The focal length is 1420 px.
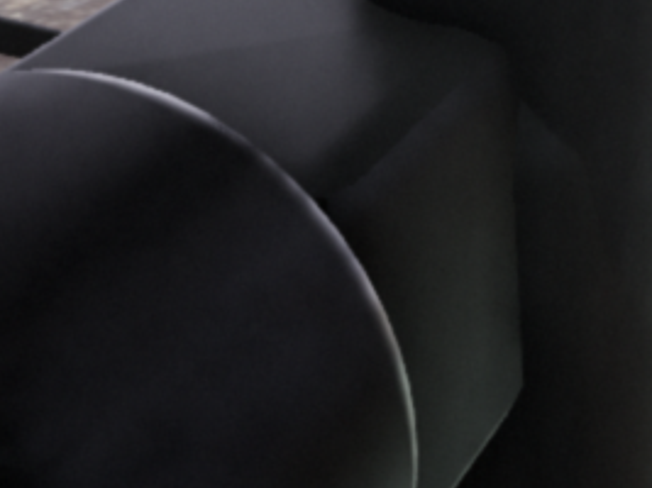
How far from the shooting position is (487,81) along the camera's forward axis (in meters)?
0.044

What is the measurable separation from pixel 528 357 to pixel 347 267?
20mm

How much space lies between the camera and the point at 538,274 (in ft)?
0.159

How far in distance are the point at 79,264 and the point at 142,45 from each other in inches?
0.77

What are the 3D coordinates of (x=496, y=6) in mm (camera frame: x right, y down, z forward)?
(5, -7, 44)

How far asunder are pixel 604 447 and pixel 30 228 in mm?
32

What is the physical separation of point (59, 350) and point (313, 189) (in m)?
0.013

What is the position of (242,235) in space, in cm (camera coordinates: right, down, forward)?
(-0.2, 0.0, 3.0)

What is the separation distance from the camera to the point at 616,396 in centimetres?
5.3

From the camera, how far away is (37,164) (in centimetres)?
2.9

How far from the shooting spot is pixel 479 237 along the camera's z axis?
0.147ft

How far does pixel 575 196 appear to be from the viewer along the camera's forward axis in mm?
48

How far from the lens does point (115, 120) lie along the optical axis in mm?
31

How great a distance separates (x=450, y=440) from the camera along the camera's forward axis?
4.6cm

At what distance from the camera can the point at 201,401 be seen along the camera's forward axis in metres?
0.027

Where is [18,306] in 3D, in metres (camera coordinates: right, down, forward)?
(-0.006, 0.001, 0.026)
